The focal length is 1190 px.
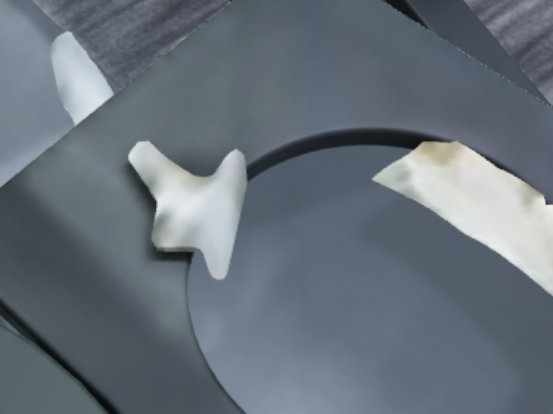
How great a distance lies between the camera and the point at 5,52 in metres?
1.314

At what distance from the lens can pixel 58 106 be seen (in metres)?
1.278

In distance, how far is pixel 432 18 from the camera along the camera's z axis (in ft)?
4.226

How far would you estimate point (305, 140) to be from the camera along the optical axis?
24.53 inches

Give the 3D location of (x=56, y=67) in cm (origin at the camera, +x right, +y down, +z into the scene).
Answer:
(-13.4, -8.6, 72.7)

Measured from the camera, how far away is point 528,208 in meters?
0.597

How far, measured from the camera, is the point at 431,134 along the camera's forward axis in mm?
631

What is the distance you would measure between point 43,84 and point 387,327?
2.130 ft

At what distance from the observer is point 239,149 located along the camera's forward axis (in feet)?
2.011

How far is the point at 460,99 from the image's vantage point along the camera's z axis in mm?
646

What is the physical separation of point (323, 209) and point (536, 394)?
174 mm

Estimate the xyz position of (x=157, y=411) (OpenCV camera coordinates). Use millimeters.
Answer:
(-53, 91, 523)

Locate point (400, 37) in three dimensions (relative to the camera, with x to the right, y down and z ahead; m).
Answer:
(0.067, -0.092, 0.668)

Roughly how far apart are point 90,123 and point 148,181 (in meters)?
0.054

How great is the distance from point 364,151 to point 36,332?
27.0cm

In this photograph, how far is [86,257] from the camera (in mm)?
566

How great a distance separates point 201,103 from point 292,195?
0.538ft

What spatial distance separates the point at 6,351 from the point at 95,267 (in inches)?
2.44
